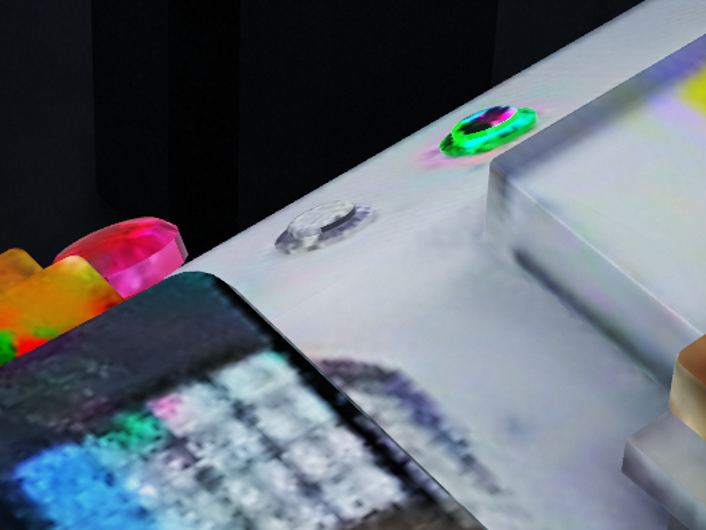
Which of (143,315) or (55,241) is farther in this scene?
(55,241)

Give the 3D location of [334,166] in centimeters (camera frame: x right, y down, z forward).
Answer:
(-0.7, -3.6, 116.6)

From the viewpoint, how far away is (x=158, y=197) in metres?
1.283

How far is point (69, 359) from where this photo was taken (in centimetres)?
65.5

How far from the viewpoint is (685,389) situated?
63.0 cm

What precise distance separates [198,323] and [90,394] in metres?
0.029

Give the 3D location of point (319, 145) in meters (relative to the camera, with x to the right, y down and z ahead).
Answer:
(-0.012, -0.043, 1.158)

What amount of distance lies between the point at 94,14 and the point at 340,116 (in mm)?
150

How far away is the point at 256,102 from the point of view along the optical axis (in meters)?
1.182

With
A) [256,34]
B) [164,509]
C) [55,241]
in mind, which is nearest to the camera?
[164,509]

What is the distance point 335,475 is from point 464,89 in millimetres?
568

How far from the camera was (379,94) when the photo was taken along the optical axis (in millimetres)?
1158

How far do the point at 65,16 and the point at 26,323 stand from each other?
743 millimetres

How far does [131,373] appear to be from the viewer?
2.142 feet

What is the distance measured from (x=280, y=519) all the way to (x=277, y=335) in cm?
4.9

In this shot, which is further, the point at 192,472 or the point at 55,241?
the point at 55,241

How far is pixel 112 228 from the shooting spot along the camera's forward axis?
0.727 metres

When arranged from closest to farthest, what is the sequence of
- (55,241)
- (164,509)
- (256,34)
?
(164,509) → (256,34) → (55,241)

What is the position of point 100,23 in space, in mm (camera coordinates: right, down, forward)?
(-99, -94, 1255)

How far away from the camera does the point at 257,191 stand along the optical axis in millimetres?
1212

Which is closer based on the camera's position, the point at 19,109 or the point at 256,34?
the point at 256,34

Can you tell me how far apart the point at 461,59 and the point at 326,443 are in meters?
0.551

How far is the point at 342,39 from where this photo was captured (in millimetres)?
1123
